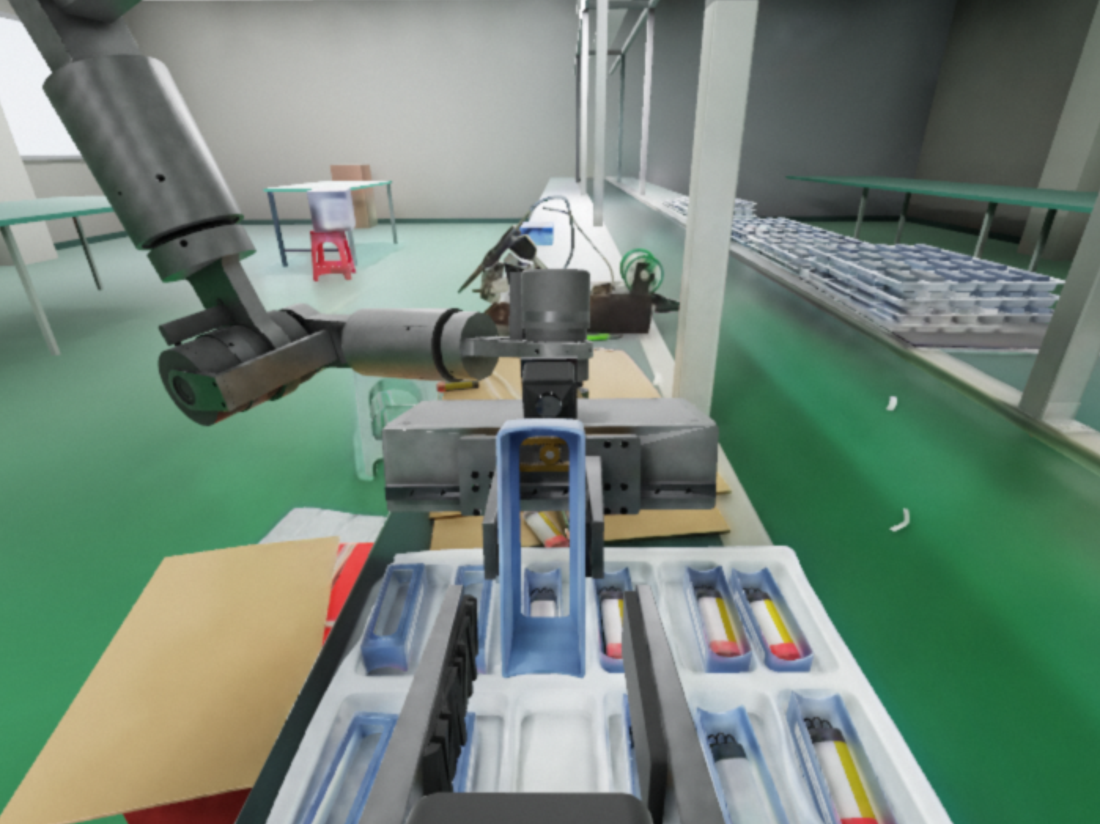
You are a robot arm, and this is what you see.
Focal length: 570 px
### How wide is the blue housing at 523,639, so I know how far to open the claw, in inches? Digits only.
1.0

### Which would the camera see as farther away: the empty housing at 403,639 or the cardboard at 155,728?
cardboard

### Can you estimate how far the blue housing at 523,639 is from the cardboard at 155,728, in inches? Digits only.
27.6

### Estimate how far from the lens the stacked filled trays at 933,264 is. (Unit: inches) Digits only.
46.8

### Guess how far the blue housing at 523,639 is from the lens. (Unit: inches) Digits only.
7.7

